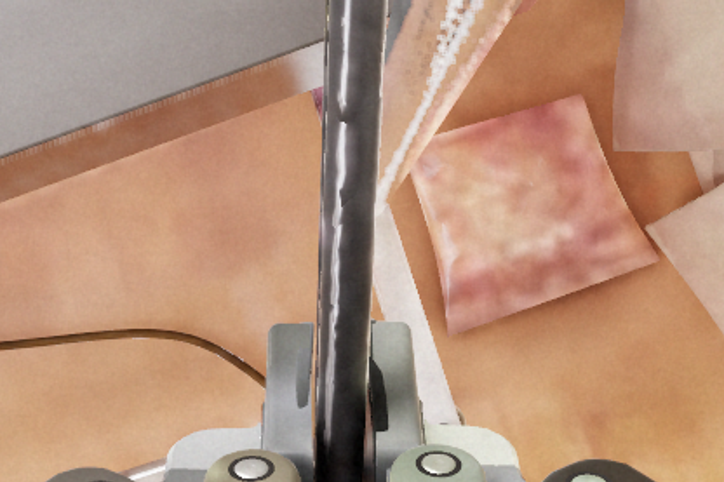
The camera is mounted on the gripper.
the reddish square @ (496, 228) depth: 878 mm
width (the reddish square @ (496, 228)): 131 mm
